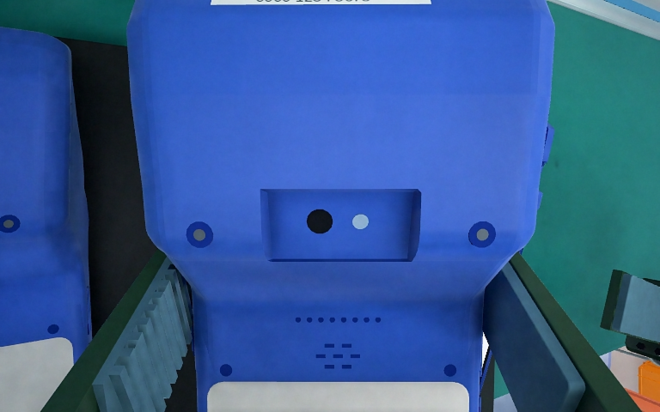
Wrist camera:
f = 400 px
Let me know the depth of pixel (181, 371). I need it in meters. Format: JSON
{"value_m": 0.180}
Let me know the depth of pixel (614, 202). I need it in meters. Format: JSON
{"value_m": 0.370}
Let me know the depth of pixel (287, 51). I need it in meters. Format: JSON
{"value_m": 0.069}
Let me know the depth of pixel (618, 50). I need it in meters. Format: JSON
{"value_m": 0.357}
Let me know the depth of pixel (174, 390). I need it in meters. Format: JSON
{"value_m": 0.179}
